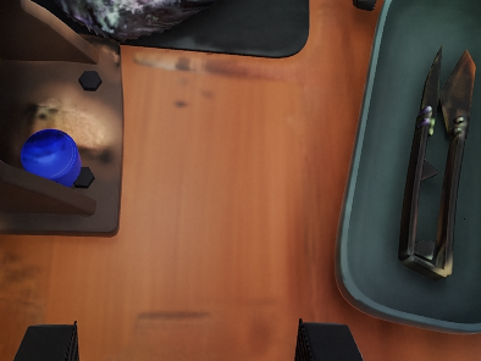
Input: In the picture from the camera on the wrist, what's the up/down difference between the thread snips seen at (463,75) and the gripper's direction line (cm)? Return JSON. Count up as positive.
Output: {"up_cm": 1.4}
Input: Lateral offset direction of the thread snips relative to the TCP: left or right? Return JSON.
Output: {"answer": "right"}
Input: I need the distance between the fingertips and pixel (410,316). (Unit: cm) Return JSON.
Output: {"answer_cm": 13.0}
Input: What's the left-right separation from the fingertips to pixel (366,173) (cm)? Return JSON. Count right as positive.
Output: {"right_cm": 7.6}
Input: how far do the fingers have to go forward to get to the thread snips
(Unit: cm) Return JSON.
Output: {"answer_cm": 17.3}
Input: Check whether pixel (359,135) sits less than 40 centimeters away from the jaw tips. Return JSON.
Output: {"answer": true}
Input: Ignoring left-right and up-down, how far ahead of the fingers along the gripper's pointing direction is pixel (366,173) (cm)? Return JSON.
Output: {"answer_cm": 14.4}
